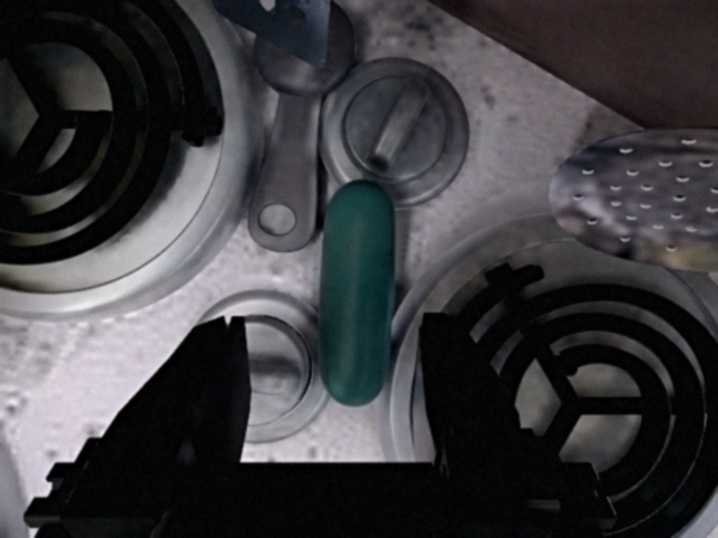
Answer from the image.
### The silver skimmer ladle near (673, 142) and the stove knob near (384, 147): which one is nearer to the camera?
the silver skimmer ladle

### What width must the gripper clear to close on the stove knob near (384, 147)? (in mm)
approx. 36 mm

### Edge to edge, how wide is the green rounded cylinder near (360, 333)? (in mm)
approx. 24 mm

### How long is it, the green rounded cylinder near (360, 333)? (in mm)
approx. 72 mm

### How far are the silver skimmer ladle near (673, 142) and the silver slotted spatula near (251, 20) from each other? (in mm)
approx. 88 mm

### Checking: how far is the green rounded cylinder near (360, 333) from my camera right now? (in mm)
approx. 138 mm

